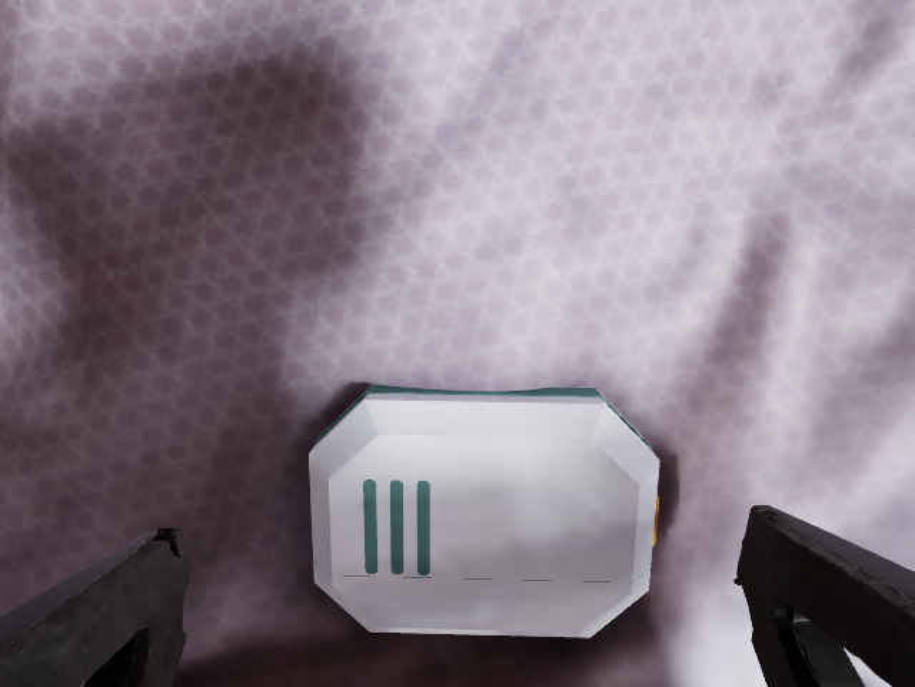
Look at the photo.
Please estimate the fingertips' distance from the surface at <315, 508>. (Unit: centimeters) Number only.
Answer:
3
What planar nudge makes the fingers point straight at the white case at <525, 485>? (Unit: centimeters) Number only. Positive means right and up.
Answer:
[+1, +1]
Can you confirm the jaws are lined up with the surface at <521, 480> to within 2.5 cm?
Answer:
yes
